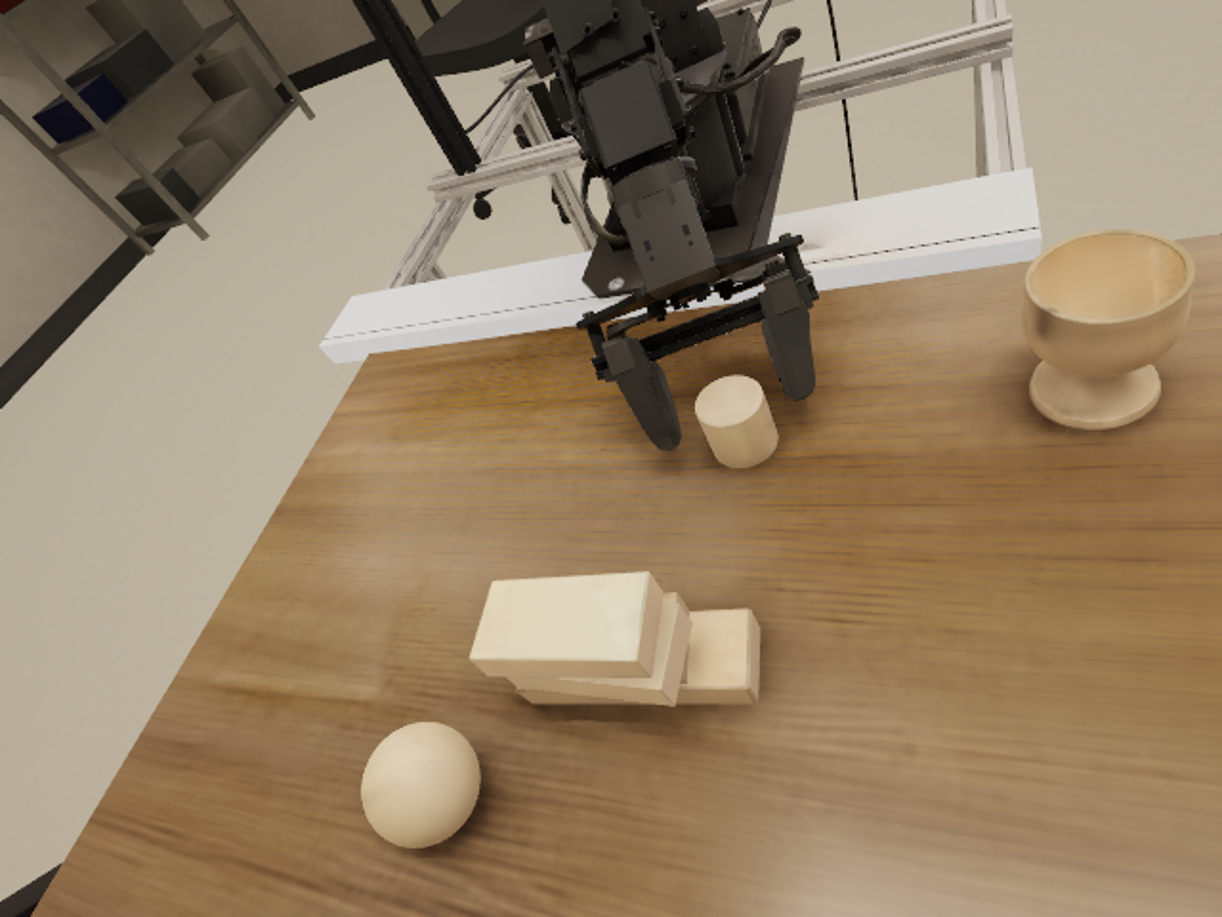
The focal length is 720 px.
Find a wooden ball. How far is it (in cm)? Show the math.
Position in the image: (407, 772)
Opposite edges: (368, 758), (471, 810)
Size in the image = sqrt((471 - 368)^2 + (810 - 758)^2) = 115 px
Physical size: about 4.0 cm
Distance = focal length * physical size / size in the image = 720 * 4.0 / 115 = 25.0 cm
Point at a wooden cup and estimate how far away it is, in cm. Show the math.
Position in the image: (1127, 285)
Opposite edges: (1086, 431), (1117, 229)
Size in the image = sqrt((1117 - 1086)^2 + (431 - 229)^2) = 204 px
Physical size: about 7.1 cm
Distance = focal length * physical size / size in the image = 720 * 7.1 / 204 = 25.1 cm
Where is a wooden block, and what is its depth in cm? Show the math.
Position in the image: (506, 639)
Opposite edges: (479, 624), (658, 624)
Size in the image = 658 - 479 = 179 px
Physical size: about 6.2 cm
Distance = focal length * physical size / size in the image = 720 * 6.2 / 179 = 24.9 cm
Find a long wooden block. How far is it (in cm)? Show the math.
Position in the image: (734, 639)
Opposite edges: (717, 609), (717, 704)
Size in the image = 704 - 609 = 95 px
Physical size: about 3.3 cm
Distance = focal length * physical size / size in the image = 720 * 3.3 / 95 = 25.0 cm
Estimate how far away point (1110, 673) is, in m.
0.218
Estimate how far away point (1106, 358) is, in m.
0.235
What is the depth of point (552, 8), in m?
0.289
